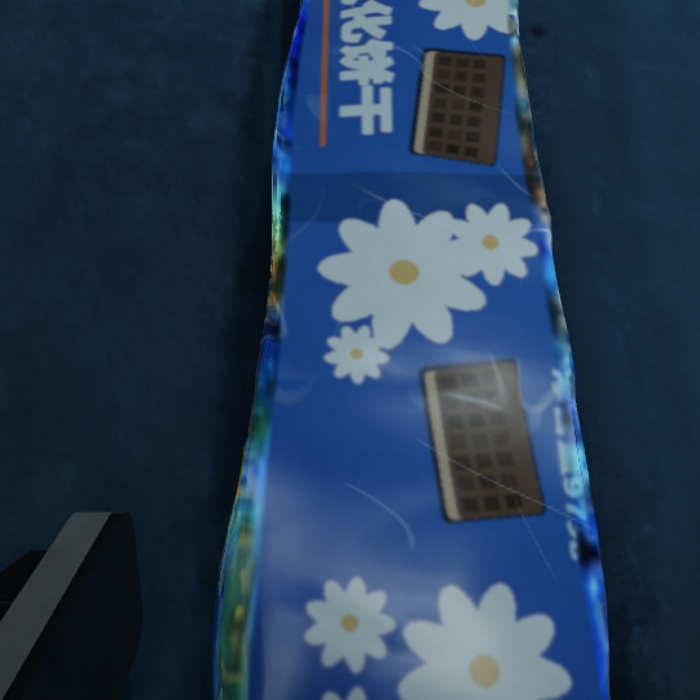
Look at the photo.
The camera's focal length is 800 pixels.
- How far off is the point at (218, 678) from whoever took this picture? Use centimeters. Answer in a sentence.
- From where the picture was taken, the point at (218, 678) is about 10.5 centimeters away.
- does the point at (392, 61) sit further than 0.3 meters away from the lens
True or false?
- False.
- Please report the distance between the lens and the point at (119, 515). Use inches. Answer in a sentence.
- From the lens, the point at (119, 515) is about 4.1 inches away.
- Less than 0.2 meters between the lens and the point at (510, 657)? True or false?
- True.
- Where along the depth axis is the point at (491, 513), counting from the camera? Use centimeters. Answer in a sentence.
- Measured from the camera, the point at (491, 513) is 11.7 centimeters away.
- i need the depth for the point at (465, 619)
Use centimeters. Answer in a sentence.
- Relative to the camera, the point at (465, 619) sits at a depth of 10.9 centimeters.
